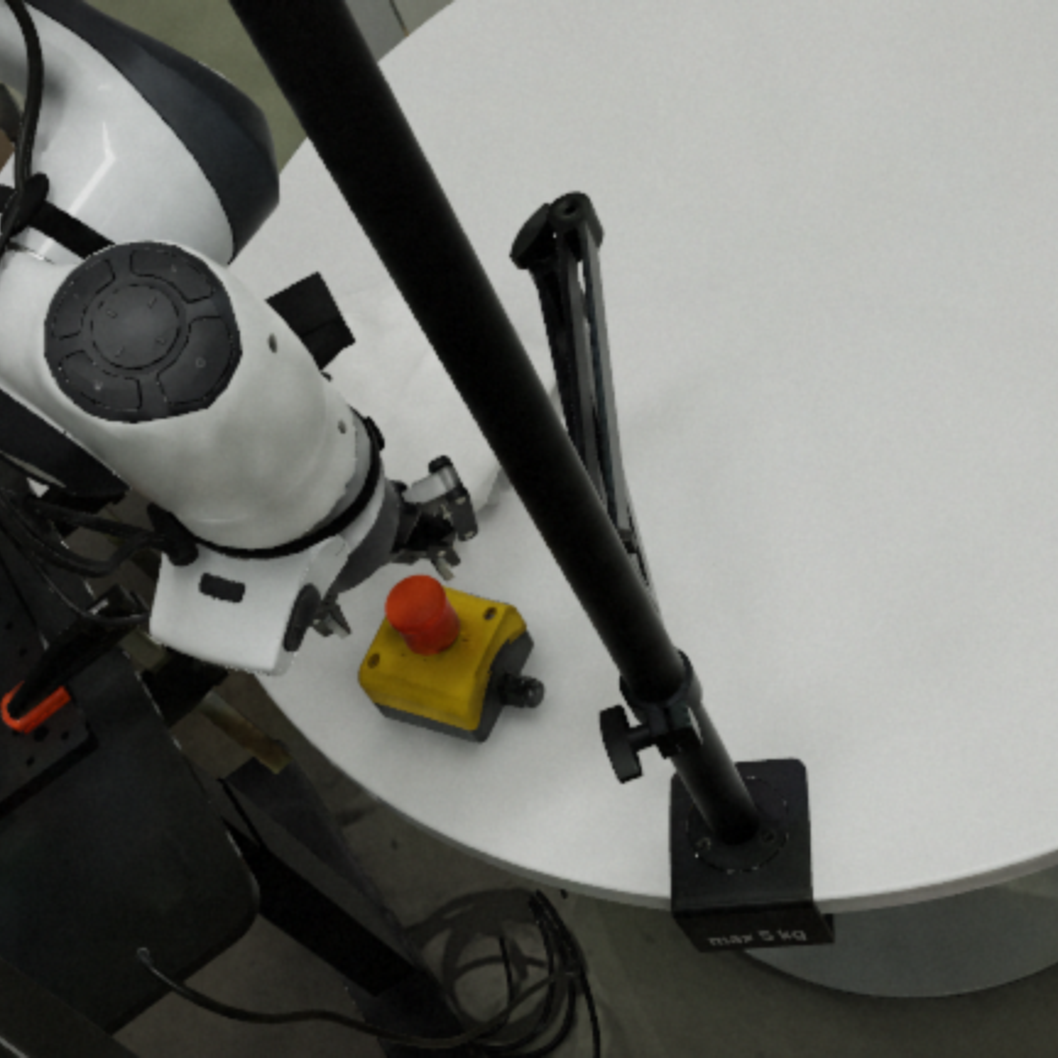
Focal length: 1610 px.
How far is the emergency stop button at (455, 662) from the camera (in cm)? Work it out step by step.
True size ≈ 10.7 cm
Edges: (375, 635), (543, 693)
Size in the image = √((543 - 375)² + (693 - 635)²) = 178 px
Distance = focal length × true size / size in the image = 1610 × 10.7 / 178 = 96.8 cm
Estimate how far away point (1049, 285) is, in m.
1.037
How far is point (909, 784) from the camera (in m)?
0.887
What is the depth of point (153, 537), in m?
0.674
